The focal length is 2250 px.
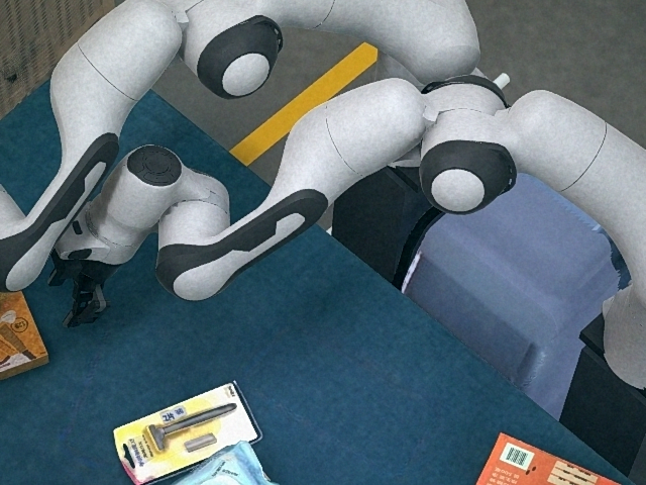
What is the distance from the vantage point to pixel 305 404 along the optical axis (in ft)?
10.488

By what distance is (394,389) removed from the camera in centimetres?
321.3

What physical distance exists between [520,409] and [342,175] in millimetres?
511

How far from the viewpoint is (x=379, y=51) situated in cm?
319.9

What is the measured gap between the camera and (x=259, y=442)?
10.389ft

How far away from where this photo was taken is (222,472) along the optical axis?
10.004ft

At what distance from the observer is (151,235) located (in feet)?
10.883

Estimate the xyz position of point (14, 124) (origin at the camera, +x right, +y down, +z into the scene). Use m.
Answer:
(-0.466, -0.178, 3.399)

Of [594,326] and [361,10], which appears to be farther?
[594,326]

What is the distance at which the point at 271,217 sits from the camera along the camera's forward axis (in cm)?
290.7

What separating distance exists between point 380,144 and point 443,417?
505mm

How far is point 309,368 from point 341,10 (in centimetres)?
55.1

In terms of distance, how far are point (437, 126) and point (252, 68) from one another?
248mm

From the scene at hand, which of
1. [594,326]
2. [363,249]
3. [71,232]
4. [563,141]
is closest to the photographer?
[563,141]

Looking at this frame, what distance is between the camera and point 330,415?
319.0 cm

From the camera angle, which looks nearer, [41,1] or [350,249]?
[350,249]

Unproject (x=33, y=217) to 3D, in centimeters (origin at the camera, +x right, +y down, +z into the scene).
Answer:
(-37.1, -3.2, 288.7)

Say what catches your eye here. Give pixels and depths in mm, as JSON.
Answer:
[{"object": "razor blister pack", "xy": [200, 431], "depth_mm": 3165}]
